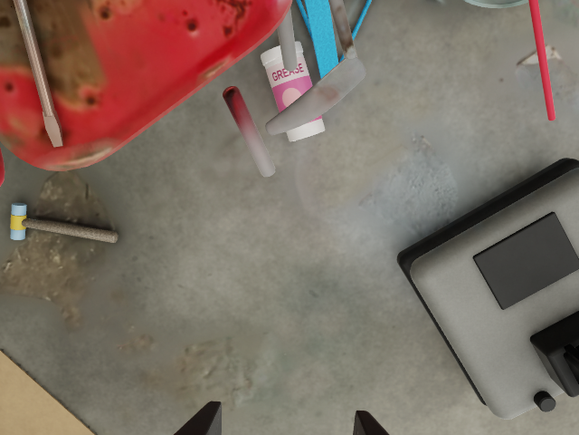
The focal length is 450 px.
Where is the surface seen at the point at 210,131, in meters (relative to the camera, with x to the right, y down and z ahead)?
(-0.202, -0.218, 1.160)

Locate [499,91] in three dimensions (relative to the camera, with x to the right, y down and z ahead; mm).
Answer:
(522, -313, 1129)

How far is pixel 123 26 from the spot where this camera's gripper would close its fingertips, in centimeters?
30.9

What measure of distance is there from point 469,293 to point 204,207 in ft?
2.249

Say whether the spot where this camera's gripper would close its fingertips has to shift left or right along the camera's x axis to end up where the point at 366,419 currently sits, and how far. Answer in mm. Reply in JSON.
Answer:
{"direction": "right", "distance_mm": 18}

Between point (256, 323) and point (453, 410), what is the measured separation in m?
0.624

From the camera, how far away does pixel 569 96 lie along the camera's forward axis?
1130 mm

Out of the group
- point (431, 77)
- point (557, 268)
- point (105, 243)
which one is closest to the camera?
point (557, 268)

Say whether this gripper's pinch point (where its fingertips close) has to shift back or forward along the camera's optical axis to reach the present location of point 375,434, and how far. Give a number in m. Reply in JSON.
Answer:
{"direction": "back", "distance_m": 0.018}

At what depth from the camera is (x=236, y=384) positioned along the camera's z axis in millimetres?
1305

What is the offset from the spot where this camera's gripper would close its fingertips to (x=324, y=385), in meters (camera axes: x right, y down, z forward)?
(0.100, 0.429, 1.191)

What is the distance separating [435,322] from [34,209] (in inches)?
42.82

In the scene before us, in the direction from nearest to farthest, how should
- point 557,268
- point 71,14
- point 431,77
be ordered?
point 71,14 < point 557,268 < point 431,77

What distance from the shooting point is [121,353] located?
129.0 centimetres

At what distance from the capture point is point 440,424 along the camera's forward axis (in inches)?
52.06

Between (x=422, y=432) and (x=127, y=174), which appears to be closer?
(x=127, y=174)

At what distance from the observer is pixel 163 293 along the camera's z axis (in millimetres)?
1251

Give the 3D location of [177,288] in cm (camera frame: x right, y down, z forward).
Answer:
(-30.7, 19.5, 124.8)

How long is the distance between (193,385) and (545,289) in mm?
956

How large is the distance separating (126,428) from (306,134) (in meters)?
1.004

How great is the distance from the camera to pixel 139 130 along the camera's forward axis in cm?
34.0

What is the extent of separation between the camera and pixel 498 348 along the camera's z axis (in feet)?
3.498

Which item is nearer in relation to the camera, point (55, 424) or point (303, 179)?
point (303, 179)

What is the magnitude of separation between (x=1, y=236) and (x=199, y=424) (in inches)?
53.62

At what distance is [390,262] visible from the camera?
4.016 ft

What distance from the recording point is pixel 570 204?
0.994 m
